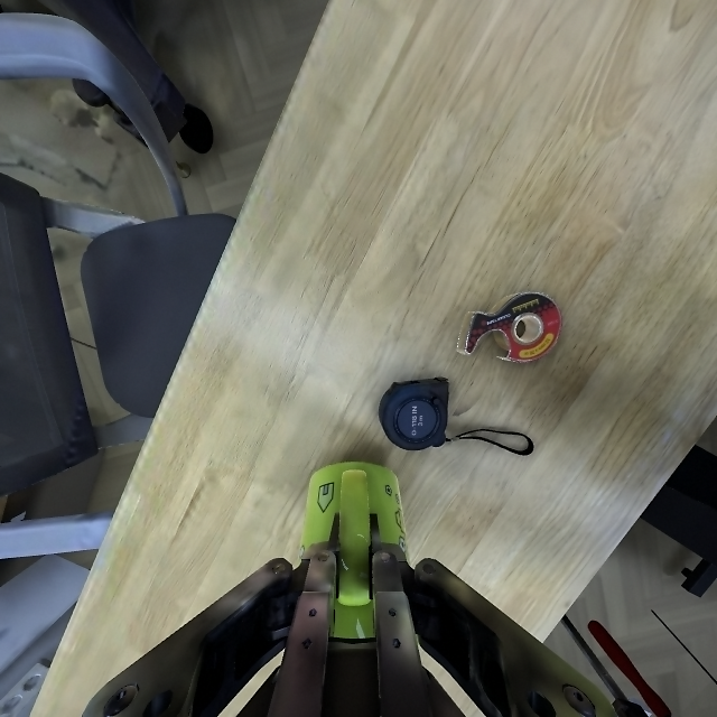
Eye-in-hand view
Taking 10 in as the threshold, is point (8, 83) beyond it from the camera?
Yes
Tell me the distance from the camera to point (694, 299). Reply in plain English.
The range from the camera to point (694, 299) is 8.1 in.
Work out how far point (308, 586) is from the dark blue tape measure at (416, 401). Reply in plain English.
The estimated distance from the dark blue tape measure at (416, 401) to point (308, 586) is 5.3 in.
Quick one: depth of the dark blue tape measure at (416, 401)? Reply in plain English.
Along the camera's viewing axis, the dark blue tape measure at (416, 401) is 7.3 in out.
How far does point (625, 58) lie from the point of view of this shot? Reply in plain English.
The range from the camera to point (625, 58) is 7.2 in.
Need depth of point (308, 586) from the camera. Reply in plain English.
The distance from the camera to point (308, 586) comes out to 3.4 in.
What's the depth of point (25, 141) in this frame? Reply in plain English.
The photo places point (25, 141) at a depth of 31.8 in.
